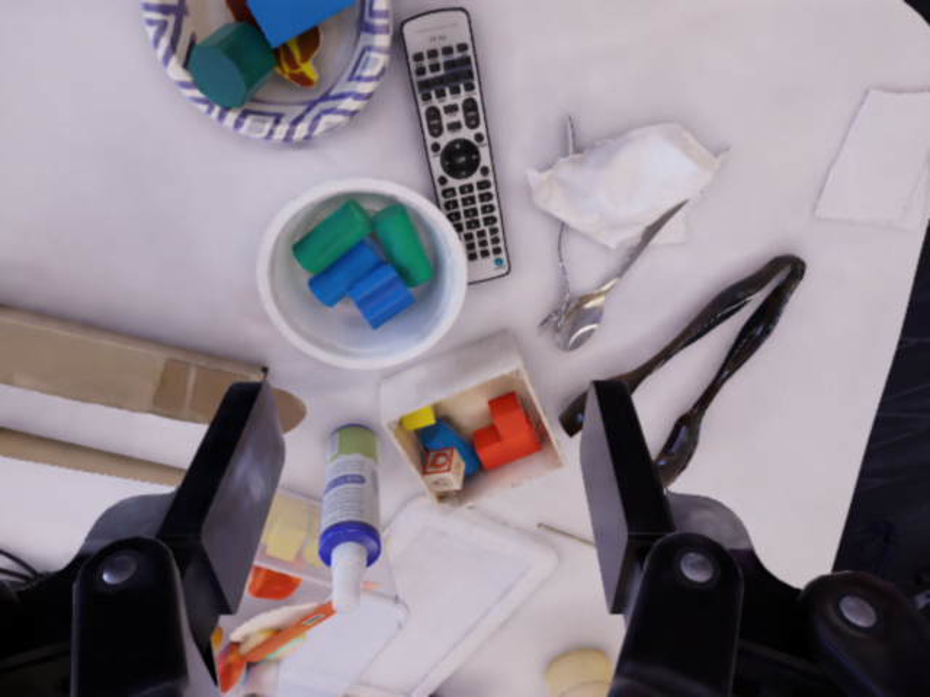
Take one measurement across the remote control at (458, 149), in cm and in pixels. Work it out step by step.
Physical size ≈ 20.5 cm
Opposite edges: (431, 8), (484, 281)
Size in the image = sqrt((484 - 431)^2 + (281 - 8)^2) = 278 px
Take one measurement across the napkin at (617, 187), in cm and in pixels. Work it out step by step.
Physical size ≈ 13.3 cm
Opposite edges: (532, 193), (710, 181)
Size in the image = sqrt((710 - 532)^2 + (193 - 181)^2) = 178 px
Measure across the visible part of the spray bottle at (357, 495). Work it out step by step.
Physical size ≈ 4.9 cm
Opposite edges: (322, 495), (380, 495)
Size in the image = 380 - 322 = 58 px
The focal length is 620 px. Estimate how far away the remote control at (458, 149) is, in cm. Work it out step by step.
Distance from the camera = focal length * physical size / size in the image = 620 * 20.5 / 278 = 45.7 cm
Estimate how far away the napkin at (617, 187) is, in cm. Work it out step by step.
Distance from the camera = focal length * physical size / size in the image = 620 * 13.3 / 178 = 46.3 cm
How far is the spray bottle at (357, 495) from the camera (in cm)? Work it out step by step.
Distance from the camera = focal length * physical size / size in the image = 620 * 4.9 / 58 = 52.4 cm
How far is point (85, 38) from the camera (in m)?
0.415
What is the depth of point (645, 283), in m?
0.569
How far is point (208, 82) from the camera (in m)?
0.397
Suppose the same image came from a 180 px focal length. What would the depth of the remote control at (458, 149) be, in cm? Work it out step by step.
Distance from the camera = focal length * physical size / size in the image = 180 * 20.5 / 278 = 13.3 cm
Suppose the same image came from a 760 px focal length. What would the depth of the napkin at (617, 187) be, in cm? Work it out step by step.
Distance from the camera = focal length * physical size / size in the image = 760 * 13.3 / 178 = 56.8 cm
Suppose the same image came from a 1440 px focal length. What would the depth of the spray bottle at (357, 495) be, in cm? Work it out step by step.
Distance from the camera = focal length * physical size / size in the image = 1440 * 4.9 / 58 = 121.7 cm
